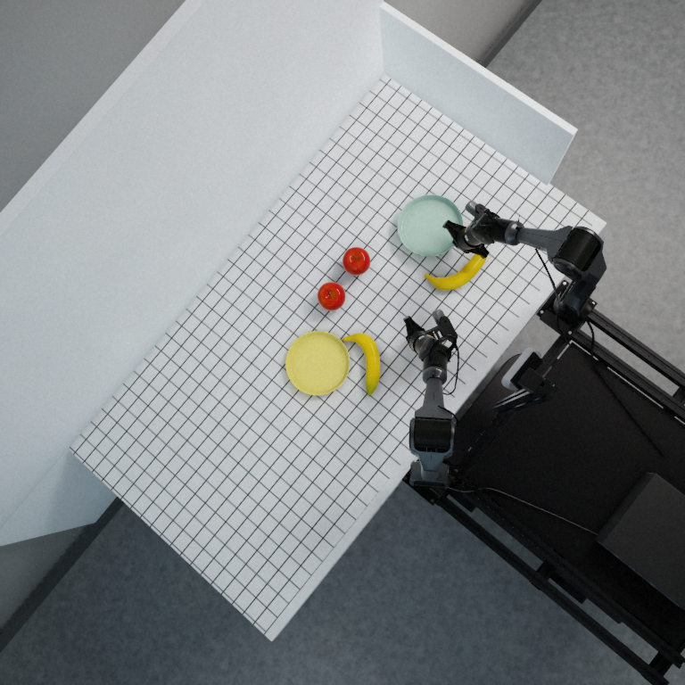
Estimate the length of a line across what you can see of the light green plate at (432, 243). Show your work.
Actual span ≈ 18.3 cm
Opposite edges: (416, 254), (442, 196)
Span in the image = sqrt((442 - 416)^2 + (254 - 196)^2) = 64 px
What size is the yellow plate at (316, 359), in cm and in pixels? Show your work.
Actual span ≈ 18.3 cm
Opposite edges: (317, 331), (317, 395)
Span in the image = 395 - 331 = 64 px
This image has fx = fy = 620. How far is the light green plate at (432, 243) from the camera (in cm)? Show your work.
Depth = focal length * actual span / span in the image = 620 * 18.3 / 64 = 177.3 cm
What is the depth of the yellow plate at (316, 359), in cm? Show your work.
Depth = focal length * actual span / span in the image = 620 * 18.3 / 64 = 177.3 cm
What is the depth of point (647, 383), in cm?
169.9
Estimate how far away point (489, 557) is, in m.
2.37
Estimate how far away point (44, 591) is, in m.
2.46
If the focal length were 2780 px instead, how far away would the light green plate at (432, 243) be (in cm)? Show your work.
Depth = focal length * actual span / span in the image = 2780 * 18.3 / 64 = 794.9 cm
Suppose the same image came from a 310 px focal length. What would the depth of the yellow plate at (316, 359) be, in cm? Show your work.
Depth = focal length * actual span / span in the image = 310 * 18.3 / 64 = 88.6 cm
